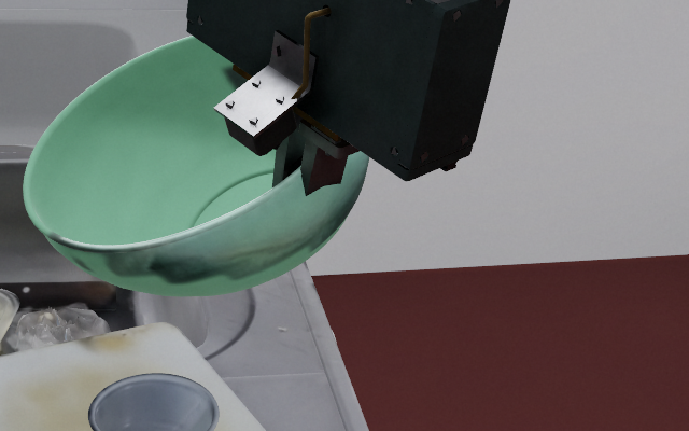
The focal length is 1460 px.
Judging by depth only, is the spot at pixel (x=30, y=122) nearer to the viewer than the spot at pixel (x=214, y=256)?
No
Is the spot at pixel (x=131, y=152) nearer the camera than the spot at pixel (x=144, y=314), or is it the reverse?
spot at pixel (x=131, y=152)
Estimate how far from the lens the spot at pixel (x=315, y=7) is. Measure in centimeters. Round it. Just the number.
63
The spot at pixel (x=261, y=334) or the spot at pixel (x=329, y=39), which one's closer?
spot at pixel (x=329, y=39)
